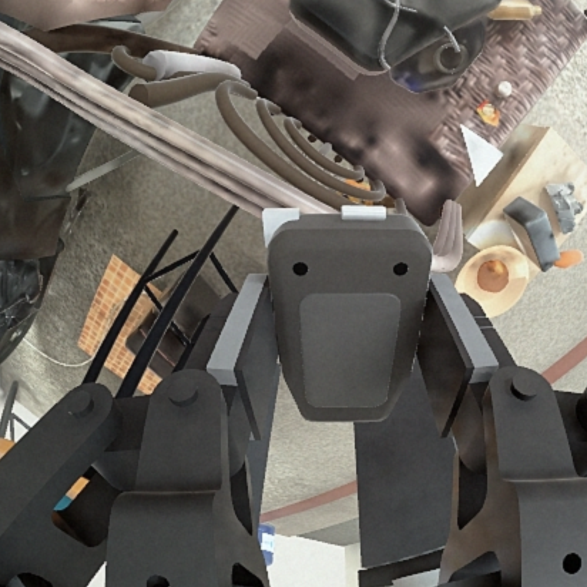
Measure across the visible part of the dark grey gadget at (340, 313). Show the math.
Actual size ~ 3.6 cm
Endpoints: (273, 316), (424, 311)
Apparent size = sqrt((424 - 273)**2 + (316 - 311)**2) = 151 px
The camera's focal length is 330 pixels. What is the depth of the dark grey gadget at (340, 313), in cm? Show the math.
Distance = focal length * actual size / apparent size = 330 * 3.6 / 151 = 7.9 cm
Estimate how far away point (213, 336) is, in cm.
6.5
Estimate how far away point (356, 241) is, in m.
0.068
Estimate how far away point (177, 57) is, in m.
0.254
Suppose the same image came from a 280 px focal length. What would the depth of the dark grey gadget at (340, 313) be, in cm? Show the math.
Distance = focal length * actual size / apparent size = 280 * 3.6 / 151 = 6.7 cm
